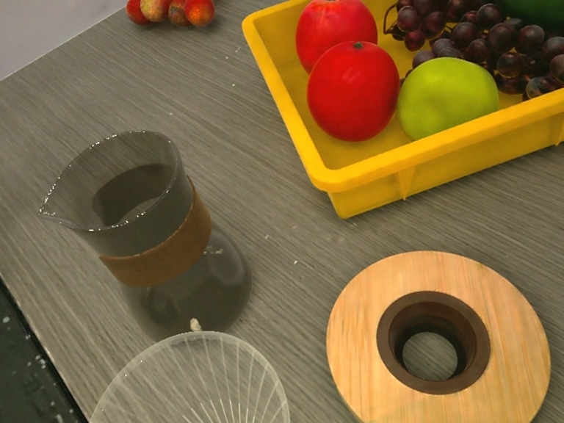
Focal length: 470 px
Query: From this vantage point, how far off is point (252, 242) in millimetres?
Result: 369
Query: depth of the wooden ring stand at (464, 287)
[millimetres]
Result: 281
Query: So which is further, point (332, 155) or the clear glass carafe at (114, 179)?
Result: point (332, 155)
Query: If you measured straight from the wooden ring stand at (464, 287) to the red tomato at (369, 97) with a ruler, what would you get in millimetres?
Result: 164
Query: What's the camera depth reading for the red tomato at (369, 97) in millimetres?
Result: 364
